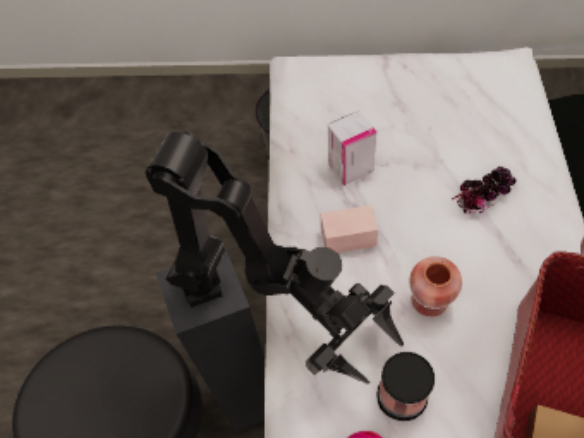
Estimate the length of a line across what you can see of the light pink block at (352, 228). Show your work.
True span ~ 11.0 cm
Opposite edges: (321, 233), (377, 225)
Span in pixels = sqrt((377 - 321)**2 + (233 - 225)**2) = 57 px
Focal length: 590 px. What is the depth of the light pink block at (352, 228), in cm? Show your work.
Distance from the camera = focal length * true span / span in pixels = 590 * 11.0 / 57 = 113.9 cm
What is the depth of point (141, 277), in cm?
193.2
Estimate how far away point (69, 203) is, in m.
2.05
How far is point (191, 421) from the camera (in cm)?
156.0
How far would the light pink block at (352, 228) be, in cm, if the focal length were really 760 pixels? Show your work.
Distance from the camera = focal length * true span / span in pixels = 760 * 11.0 / 57 = 146.7 cm
